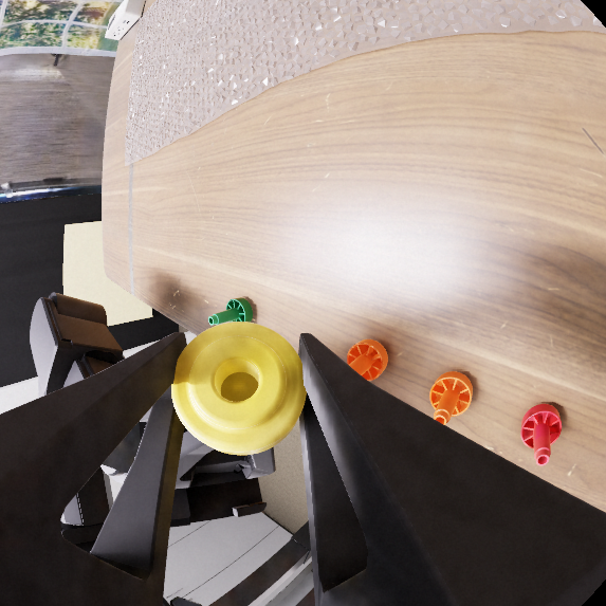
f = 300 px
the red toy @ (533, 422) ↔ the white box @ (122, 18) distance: 948 mm
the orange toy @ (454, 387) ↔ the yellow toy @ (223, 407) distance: 194 mm
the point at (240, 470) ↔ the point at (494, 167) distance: 245 mm
